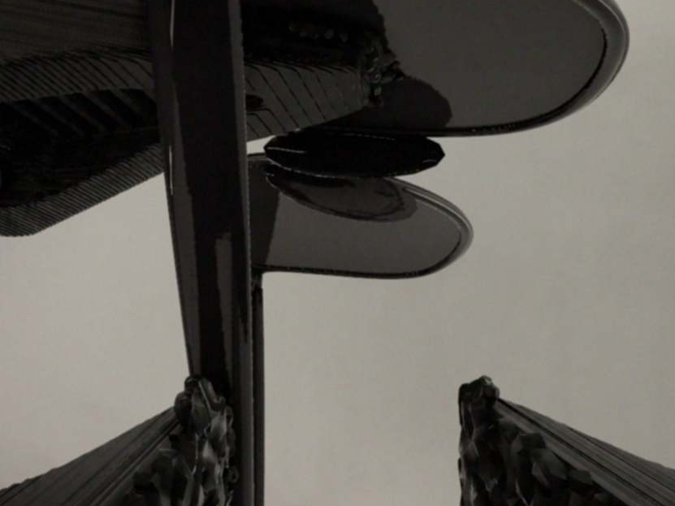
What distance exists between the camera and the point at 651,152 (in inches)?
10.42

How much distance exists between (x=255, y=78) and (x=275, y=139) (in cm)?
3.5

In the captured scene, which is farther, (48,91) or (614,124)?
(614,124)

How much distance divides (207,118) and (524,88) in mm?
51

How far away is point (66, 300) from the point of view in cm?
51.3

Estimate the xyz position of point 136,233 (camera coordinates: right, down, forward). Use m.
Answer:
(-0.114, -0.011, 0.475)

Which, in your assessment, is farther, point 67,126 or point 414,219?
point 414,219

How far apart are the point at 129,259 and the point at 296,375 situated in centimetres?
16.6

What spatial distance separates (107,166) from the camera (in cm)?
13.1

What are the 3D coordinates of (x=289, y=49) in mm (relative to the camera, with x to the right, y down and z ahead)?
(-6, -25, 102)

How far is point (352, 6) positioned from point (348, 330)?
0.800ft

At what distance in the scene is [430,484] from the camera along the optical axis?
288 mm

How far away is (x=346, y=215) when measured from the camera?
0.505 feet

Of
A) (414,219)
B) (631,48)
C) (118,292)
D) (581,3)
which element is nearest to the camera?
(581,3)

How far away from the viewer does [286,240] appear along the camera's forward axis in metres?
0.197

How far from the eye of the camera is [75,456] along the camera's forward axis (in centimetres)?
45.4

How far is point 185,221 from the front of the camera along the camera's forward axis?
3.34 inches

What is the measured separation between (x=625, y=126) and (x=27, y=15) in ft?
0.717

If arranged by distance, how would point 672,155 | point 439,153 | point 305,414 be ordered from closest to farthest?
point 439,153, point 672,155, point 305,414

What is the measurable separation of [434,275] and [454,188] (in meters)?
0.034

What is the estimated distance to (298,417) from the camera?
0.342 meters

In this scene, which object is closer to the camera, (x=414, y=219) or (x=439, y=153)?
(x=439, y=153)

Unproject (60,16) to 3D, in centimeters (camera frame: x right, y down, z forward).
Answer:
(-3.3, -2.8, 9.8)
